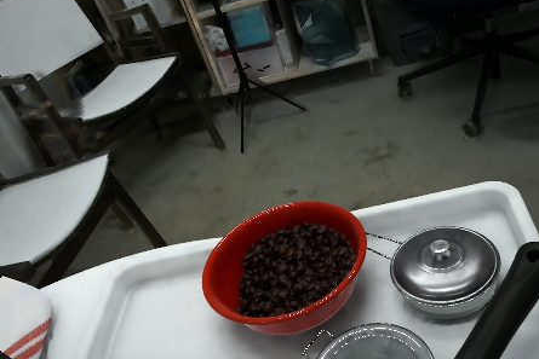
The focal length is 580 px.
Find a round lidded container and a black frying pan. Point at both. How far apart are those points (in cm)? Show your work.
Round lidded container: pixel (460, 256), depth ≈ 51.4 cm
Black frying pan: pixel (483, 335), depth ≈ 39.4 cm
Difference across the image ≈ 3.8 cm
Depth difference = 51.4 - 39.4 = 12.0 cm
Total distance = √(difference across the image² + depth difference²) = √(3.8² + 12.0²) = 12.6 cm
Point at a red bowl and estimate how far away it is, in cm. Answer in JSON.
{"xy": [222, 262], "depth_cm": 58.8}
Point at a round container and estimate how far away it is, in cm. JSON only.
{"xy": [476, 304], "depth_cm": 50.0}
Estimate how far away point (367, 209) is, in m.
0.616
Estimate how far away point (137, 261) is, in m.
0.656
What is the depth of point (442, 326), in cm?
50.6
